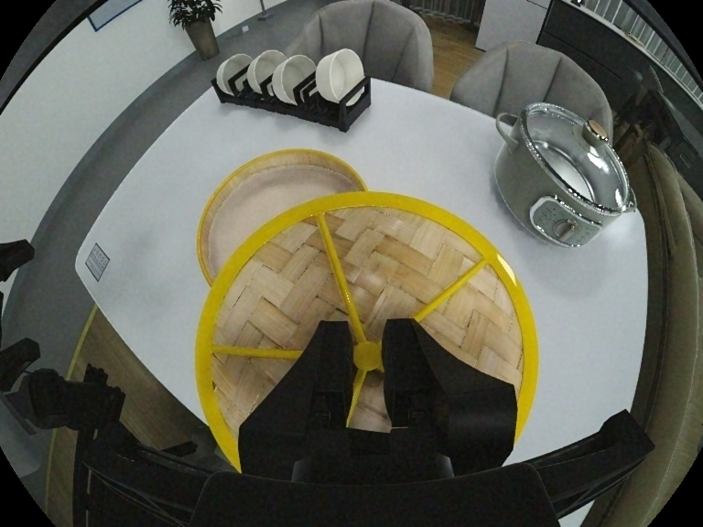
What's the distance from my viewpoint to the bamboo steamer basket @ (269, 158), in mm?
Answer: 330
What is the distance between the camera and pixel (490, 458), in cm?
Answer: 4.5
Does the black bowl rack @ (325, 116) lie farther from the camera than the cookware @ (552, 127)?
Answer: yes
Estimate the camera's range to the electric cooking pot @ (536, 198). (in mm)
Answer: 323
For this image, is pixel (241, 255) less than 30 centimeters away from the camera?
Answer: yes
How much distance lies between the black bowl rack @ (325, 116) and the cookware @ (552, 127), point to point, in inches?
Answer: 16.0
